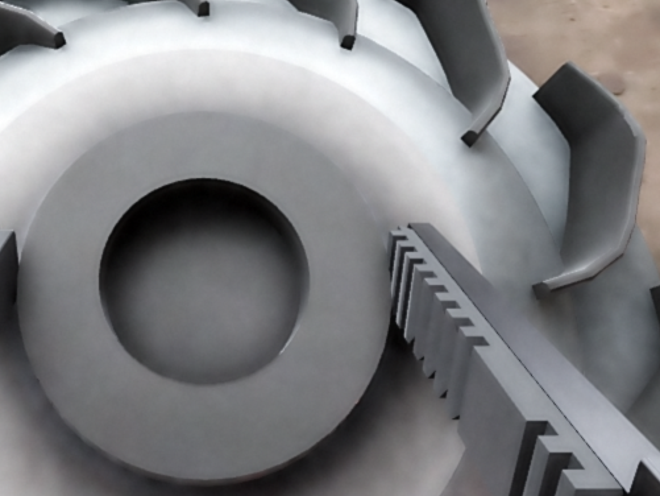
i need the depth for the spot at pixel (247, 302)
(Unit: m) approximately 0.107 meters
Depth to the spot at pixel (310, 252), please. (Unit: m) approximately 0.102 meters
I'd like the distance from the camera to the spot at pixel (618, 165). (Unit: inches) approximately 5.6 inches
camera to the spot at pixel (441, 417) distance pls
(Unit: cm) approximately 10.8 centimeters
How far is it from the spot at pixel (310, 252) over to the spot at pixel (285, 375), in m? approximately 0.020 meters
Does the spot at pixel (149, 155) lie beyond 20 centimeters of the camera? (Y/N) N
